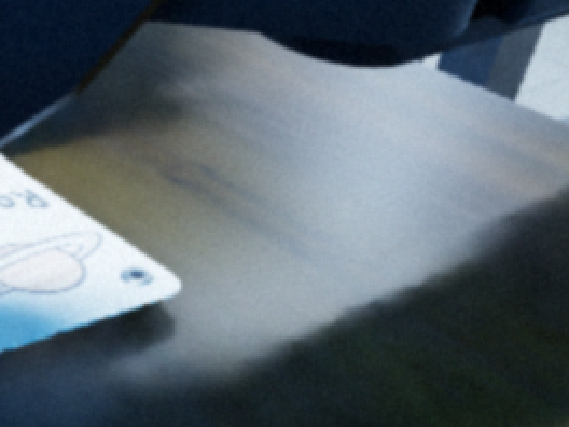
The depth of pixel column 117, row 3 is 17.9 centimetres.
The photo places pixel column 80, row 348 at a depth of 28.1 centimetres.
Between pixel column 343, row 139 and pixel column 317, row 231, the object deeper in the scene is pixel column 343, row 139.
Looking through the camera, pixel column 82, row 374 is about 27.1 centimetres away.
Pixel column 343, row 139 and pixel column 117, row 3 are 28.9 centimetres apart.
